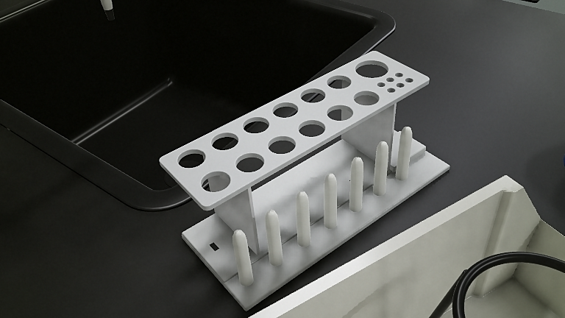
**Pick the nearer of the black tripod stand at <458, 311> and the spot at <391, 291>.
[1] the spot at <391, 291>
[2] the black tripod stand at <458, 311>**
[2]

**Pick the nearer of the white test tube rack at <247, 230> and the spot at <517, 30>.
[1] the spot at <517, 30>
[2] the white test tube rack at <247, 230>**
[2]

**Pick the nearer of the spot at <46, 116> and the spot at <498, 132>.
[1] the spot at <498, 132>
[2] the spot at <46, 116>**
[1]

**Pick the nearer of the spot at <285, 163> and the spot at <504, 36>.
[1] the spot at <504, 36>
[2] the spot at <285, 163>**
[2]

**Give me the depth of the spot at <201, 173>.
[1] 13 centimetres
[2] 40 centimetres
[3] 23 centimetres
[4] 8 centimetres**
[2]

